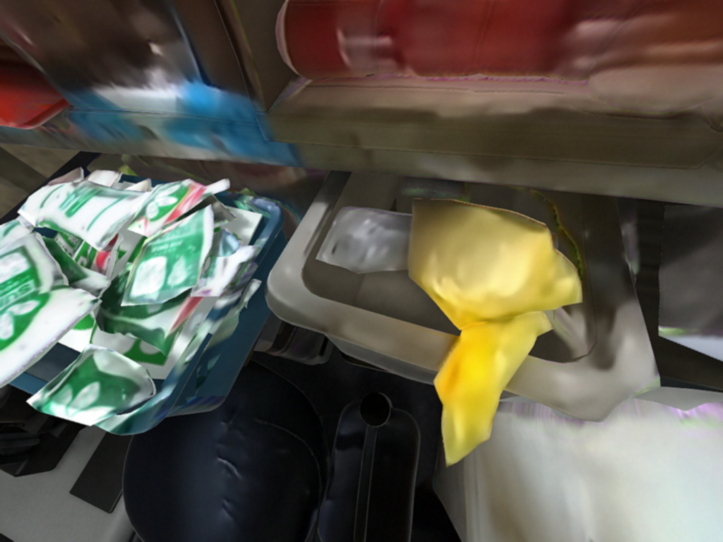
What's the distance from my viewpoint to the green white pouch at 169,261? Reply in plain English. In this image, the depth of the green white pouch at 169,261 is roughly 23.2 centimeters.
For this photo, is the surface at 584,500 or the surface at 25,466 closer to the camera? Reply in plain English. Between the surface at 584,500 and the surface at 25,466, the one more in the foreground is the surface at 584,500.
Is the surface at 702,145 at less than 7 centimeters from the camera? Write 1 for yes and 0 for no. 0
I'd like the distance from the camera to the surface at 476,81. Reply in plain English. In camera coordinates, the surface at 476,81 has a depth of 15.2 centimeters.
